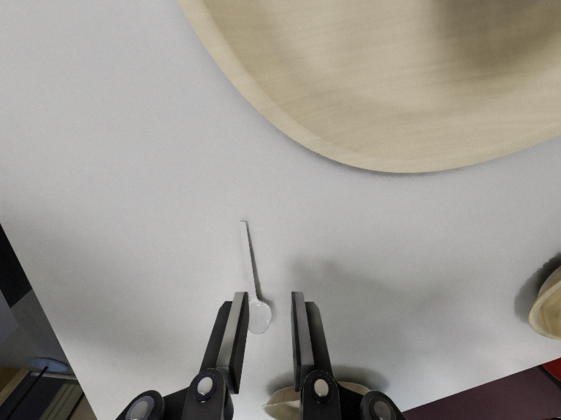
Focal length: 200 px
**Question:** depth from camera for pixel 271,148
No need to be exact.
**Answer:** ~14 centimeters.

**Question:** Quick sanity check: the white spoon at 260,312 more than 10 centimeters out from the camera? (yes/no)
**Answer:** Yes.

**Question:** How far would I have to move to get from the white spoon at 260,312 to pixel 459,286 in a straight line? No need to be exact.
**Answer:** ~23 centimeters.

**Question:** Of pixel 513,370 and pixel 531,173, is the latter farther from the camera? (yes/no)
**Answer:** No.

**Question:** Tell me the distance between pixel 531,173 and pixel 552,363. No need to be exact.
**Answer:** ~53 centimeters.

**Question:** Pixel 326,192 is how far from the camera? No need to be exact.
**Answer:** ~16 centimeters.

